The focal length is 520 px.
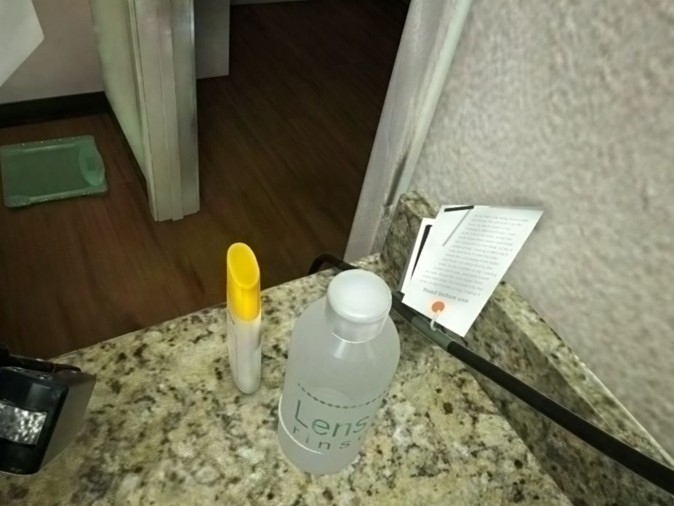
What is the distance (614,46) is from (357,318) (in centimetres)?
19.1

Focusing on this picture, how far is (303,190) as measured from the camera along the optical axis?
1829 millimetres

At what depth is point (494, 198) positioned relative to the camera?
0.366 m

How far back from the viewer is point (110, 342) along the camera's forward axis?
377 mm

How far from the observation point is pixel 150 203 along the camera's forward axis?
1.595 meters

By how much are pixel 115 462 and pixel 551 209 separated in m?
0.312

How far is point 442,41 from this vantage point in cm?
35.0

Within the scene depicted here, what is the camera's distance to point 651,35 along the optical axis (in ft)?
0.823

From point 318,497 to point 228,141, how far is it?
1764mm

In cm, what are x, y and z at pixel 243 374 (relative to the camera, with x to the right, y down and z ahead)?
(-6.1, 8.0, 34.3)

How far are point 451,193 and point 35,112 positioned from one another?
1.872 meters

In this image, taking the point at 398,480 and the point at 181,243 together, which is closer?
the point at 398,480

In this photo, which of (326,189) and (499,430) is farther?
(326,189)

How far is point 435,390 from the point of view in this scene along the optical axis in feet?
1.289

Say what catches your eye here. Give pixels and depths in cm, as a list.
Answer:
- face lotion container [249,368]: 33.7 cm
- bathroom scales [39,171]: 163.5 cm
- translucent bottle [355,384]: 24.8 cm

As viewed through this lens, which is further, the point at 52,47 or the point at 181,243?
the point at 52,47

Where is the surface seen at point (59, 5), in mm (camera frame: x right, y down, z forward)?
(-871, -777, 1618)

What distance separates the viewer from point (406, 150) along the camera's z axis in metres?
0.416
